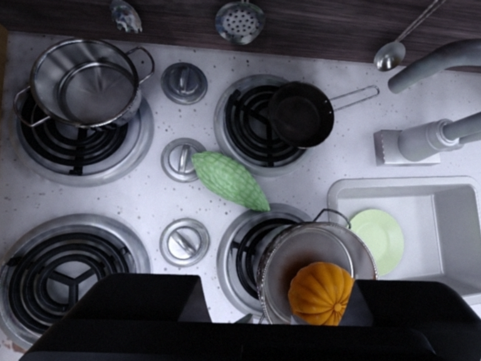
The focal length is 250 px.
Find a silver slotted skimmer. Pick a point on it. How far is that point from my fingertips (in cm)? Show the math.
Where the fingertips would meet: pixel (272, 320), depth ≈ 14.6 cm
Silver slotted skimmer: pixel (260, 15), depth ≈ 23.4 cm
Forward = object depth − fingertip depth = 23.4 − 14.6 = 8.8 cm
Right of the fingertips ≈ -1.3 cm
Down from the fingertips ≈ -24.0 cm
Distance = √(forward² + right² + down²) = √(8.8² + (-1.3)² + (-24.0)²) = 25.6 cm
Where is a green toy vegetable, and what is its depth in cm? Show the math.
Position in the image: (215, 177)
Edge pixels: (191, 158), (267, 200)
Size in pixels = √((267 − 191)² + (200 − 158)²) = 87 px
True size ≈ 9.1 cm
Depth = focal length × true size / size in pixels = 250 × 9.1 / 87 = 26.1 cm
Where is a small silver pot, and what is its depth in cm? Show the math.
Position in the image: (62, 73)
Edge pixels: (81, 127), (87, 37)
Size in pixels = √((87 − 81)² + (127 − 37)²) = 90 px
True size ≈ 8.5 cm
Depth = focal length × true size / size in pixels = 250 × 8.5 / 90 = 23.6 cm
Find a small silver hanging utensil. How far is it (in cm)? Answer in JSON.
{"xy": [128, 22], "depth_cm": 23.7}
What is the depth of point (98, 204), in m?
0.253
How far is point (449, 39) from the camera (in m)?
0.308
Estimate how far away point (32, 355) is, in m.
0.033
